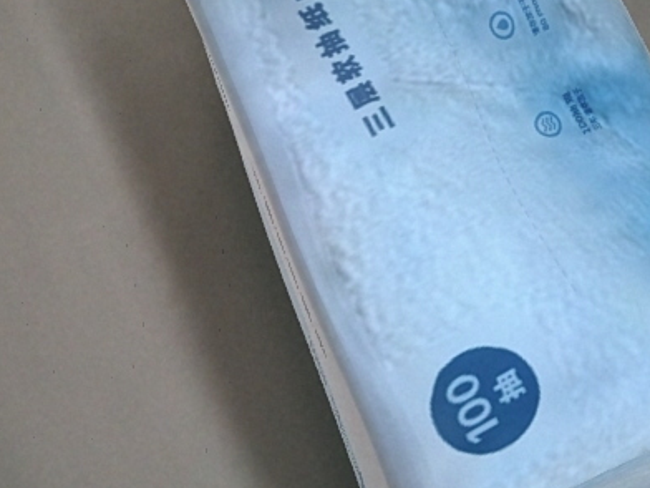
Tell me how much more distant the spot at pixel <22, 45> is than the spot at pixel <397, 163>. Approx. 4.0 inches
What is the distance between the white tissue packet at pixel <513, 419> and the spot at pixel <538, 377>, measured point to point? Approx. 0.4 inches
Estimate depth: the spot at pixel <557, 307>. Approx. 16.1 inches
Which of the spot at pixel <113, 171> or the spot at pixel <538, 377> is the shorter distance from the camera? The spot at pixel <538, 377>
Find out if the white tissue packet at pixel <513, 419> is farther than 40 inches from the camera
(yes/no) No
